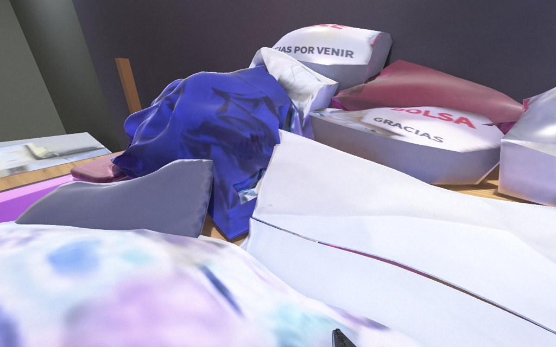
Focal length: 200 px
Could you tell me the side and height adjustment to line the gripper up with the white pattern paper @ x=443, y=241, in cm? Return JSON. Use signs: + is right and up.

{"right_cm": 11.4, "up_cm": 0.3}

Move the end effector until it points at pixel x=340, y=123 — how far in each direction, sideways and vertical, in cm? Return JSON. Positive means right and up.

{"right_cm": 7.0, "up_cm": 13.4}

How far must the end effector move forward until its tips are level with pixel x=339, y=152, in cm? Return JSON.

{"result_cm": 18.3}

Operator question: is the folded dark grey cloth @ x=138, y=201 on the right of the gripper? Return JSON.

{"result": false}

How far should I advance the hand so its fingertips are level with the white pattern paper @ x=443, y=241, in cm? Return JSON.

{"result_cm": 9.3}

I need the distance from the fingertips to pixel x=420, y=178. Answer in cm. Return JSON.

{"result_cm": 28.8}

